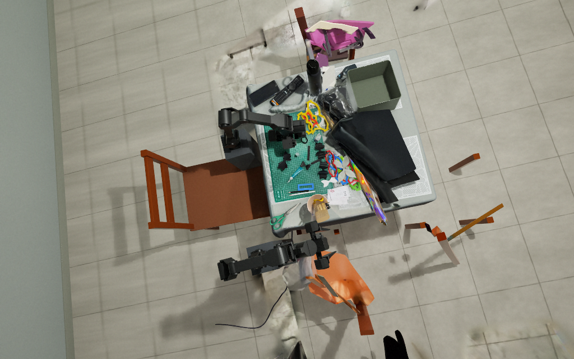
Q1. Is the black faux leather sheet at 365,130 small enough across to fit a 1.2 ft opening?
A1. yes

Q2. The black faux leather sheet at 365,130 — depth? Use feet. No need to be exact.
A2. around 5 ft

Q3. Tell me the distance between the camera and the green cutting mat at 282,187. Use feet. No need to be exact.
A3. around 6 ft

